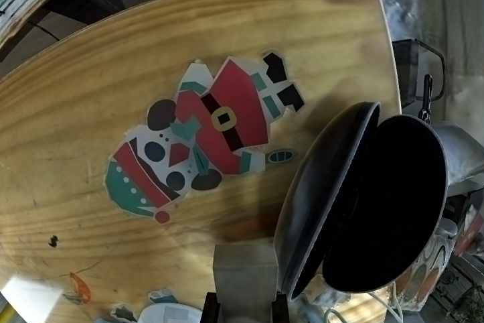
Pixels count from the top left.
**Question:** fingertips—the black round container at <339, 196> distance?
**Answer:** Roughly 11.3 centimeters

